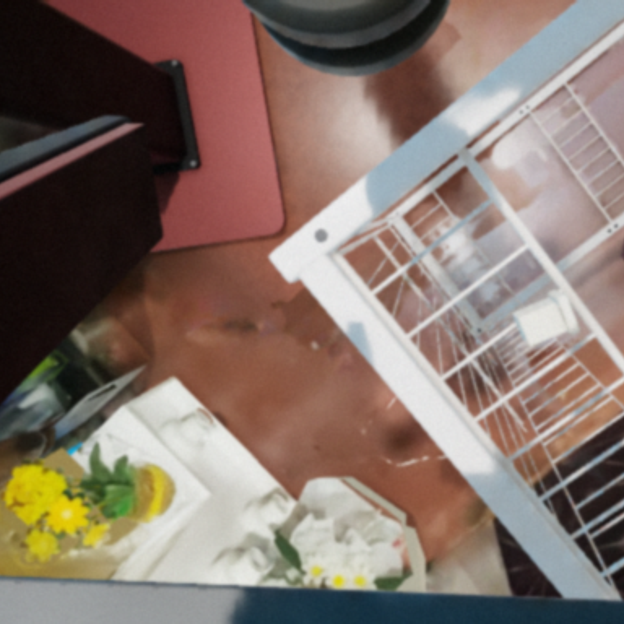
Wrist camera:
- In the left-right direction, how far is the point at (577, 18) from the fingers, in inches?
= right: 3.0
- fingertips to the point at (515, 85), forward component along the gripper's pointing direction only, in inches? Leave out the unit.
= 6.1
- Tell me the gap between the fingertips and the point at (465, 452). Answer in inches. Leave out the unit.
= 7.9
